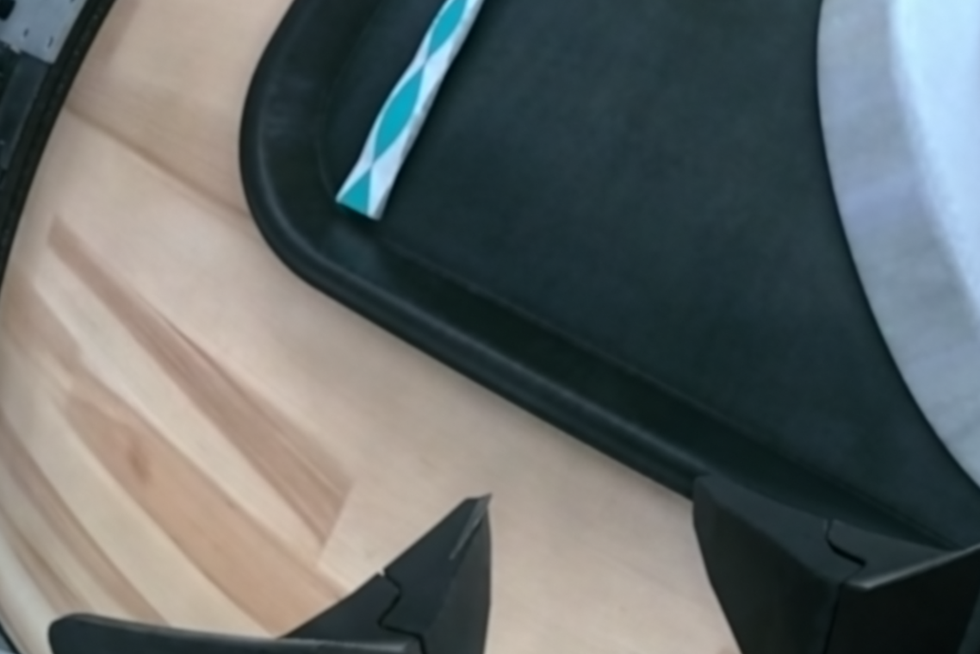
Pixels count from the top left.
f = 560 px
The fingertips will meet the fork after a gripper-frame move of 37 mm left, 114 mm up and 79 mm forward.
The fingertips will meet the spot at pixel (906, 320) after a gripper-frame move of 90 mm right, 35 mm up and 26 mm forward.
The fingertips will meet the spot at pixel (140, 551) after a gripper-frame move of 186 mm left, 84 mm down and 86 mm forward.
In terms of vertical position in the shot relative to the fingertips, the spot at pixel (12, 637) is further down.
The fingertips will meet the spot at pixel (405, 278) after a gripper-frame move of 46 mm left, 40 mm up and 62 mm forward.
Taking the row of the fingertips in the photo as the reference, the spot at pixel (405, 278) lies above it.
